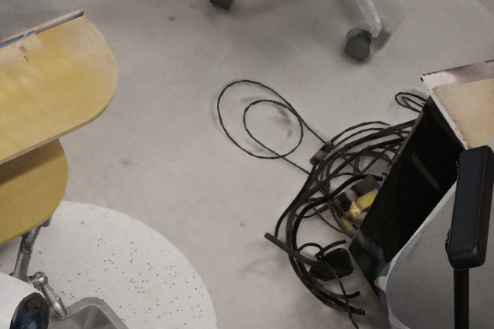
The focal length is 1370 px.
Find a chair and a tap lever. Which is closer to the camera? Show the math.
Chair: pixel (356, 49), depth ≈ 330.9 cm
Tap lever: pixel (39, 282), depth ≈ 197.3 cm
Depths: 197.3 < 330.9
Closer: tap lever
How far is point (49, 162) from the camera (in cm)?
185.6
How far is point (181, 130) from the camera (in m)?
3.07
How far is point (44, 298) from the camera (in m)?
1.41
